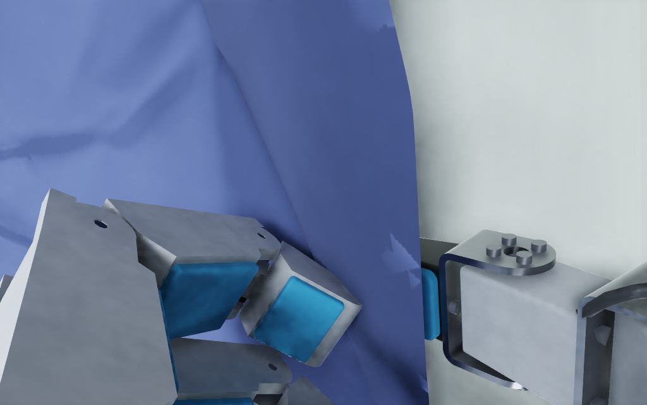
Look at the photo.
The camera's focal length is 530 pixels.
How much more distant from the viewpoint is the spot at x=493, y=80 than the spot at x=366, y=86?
54 millimetres
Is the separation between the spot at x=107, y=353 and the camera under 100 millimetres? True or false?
true
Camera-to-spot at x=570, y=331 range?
114 millimetres
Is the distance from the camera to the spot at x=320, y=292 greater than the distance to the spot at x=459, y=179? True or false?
false
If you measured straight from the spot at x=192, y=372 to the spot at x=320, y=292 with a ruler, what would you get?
40 millimetres
